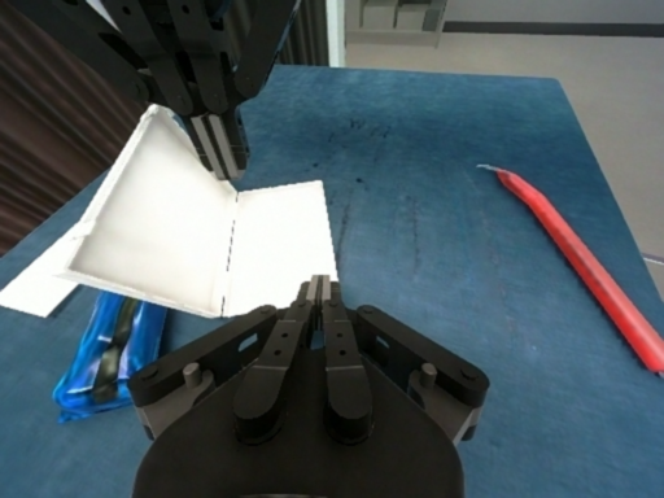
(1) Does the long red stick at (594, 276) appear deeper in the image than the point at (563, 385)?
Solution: yes
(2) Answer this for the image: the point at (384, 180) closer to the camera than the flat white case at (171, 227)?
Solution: no
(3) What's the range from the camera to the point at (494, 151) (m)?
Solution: 0.258 metres
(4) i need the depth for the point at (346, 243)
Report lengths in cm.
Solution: 20.5 centimetres
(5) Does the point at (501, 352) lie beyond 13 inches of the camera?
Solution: no
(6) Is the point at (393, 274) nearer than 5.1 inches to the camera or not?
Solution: no
